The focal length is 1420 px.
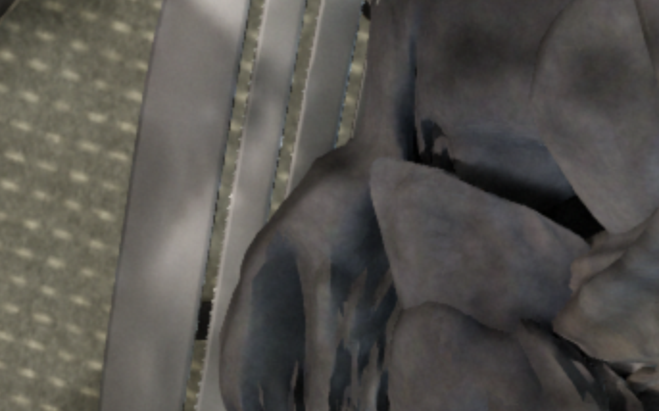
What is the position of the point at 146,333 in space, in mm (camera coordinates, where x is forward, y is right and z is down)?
(702, -90, 63)

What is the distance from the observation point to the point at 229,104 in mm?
670

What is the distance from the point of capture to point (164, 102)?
26.61 inches

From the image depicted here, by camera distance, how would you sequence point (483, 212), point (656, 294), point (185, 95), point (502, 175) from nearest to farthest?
1. point (656, 294)
2. point (483, 212)
3. point (502, 175)
4. point (185, 95)

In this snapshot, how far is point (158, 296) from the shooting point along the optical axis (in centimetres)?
69.7

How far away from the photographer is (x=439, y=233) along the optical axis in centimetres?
59.2

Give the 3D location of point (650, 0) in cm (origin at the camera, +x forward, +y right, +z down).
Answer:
(35.8, 8.1, -5.2)

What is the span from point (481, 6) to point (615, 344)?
0.501 ft

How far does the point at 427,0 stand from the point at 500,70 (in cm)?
5.4

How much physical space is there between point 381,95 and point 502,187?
0.067 m

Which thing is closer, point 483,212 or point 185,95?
point 483,212

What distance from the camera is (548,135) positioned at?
21.30 inches

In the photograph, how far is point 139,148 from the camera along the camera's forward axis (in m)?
0.684

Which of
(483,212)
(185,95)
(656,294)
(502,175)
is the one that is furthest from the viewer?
(185,95)

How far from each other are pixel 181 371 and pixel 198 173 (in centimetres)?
10.1

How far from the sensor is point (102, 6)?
112.5cm

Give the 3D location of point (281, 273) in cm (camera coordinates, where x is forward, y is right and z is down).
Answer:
(64.4, -2.2, 3.1)

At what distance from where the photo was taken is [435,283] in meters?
0.597

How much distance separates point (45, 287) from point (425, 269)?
0.650 meters

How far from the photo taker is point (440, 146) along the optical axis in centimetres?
62.7

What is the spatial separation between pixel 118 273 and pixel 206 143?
82 millimetres

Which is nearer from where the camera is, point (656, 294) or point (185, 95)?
point (656, 294)

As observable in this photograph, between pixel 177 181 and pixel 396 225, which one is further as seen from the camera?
pixel 177 181
